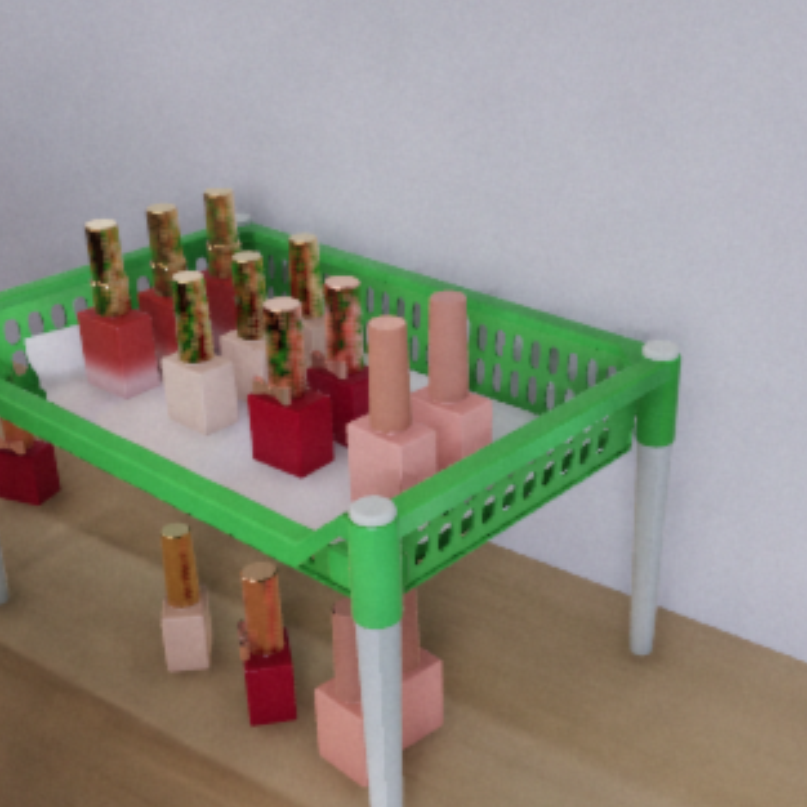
Input: how wide would u say the pale bottle near (x=202, y=400) is
In m, please.
Output: 0.035 m
Input: Before the grasp: does the red gradient bottle near (x=114, y=346) fit within a 0.023 m grip aperture? Yes or no?
Output: no
Input: If I'm looking through this camera, how far away is the green rack near (x=377, y=609), in m?
Output: 0.465 m
Input: Compute the depth of the pale bottle near (x=202, y=400) in camera coordinates. In m, please.
Output: 0.595 m
